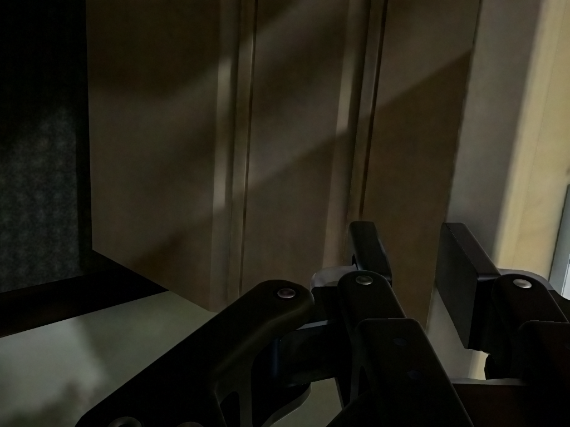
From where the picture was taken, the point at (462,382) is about 9.6 cm away.
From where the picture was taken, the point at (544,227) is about 22.2 cm away.
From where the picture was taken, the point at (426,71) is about 39.5 cm away.
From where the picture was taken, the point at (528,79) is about 15.0 cm away.
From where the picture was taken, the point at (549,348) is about 9.3 cm away.
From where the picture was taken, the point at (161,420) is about 8.3 cm away.
